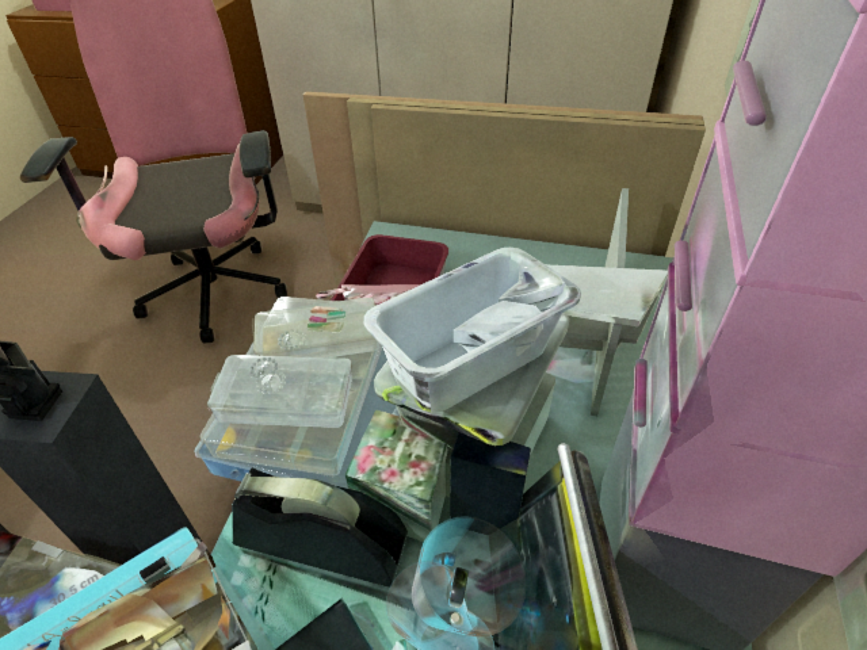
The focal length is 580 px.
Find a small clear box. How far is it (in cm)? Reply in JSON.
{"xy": [308, 382], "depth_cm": 72.7}
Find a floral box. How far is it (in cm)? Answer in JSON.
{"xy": [398, 470], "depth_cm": 66.8}
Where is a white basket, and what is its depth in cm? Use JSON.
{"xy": [419, 328], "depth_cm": 64.7}
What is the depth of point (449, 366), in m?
0.540
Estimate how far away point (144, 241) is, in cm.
178.8
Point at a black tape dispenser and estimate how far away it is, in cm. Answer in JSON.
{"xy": [323, 515], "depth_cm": 64.6}
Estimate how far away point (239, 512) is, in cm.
67.2
